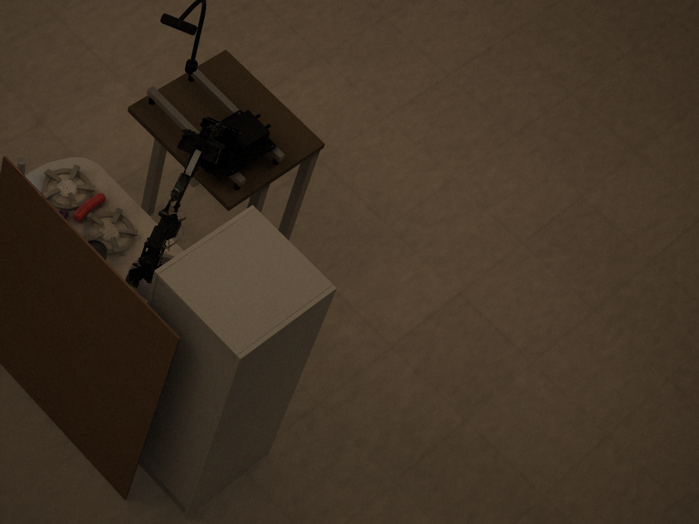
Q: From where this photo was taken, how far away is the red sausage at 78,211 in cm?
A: 388 cm.
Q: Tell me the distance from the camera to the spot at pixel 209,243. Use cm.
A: 350 cm.
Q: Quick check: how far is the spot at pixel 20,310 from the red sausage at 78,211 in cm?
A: 30 cm.
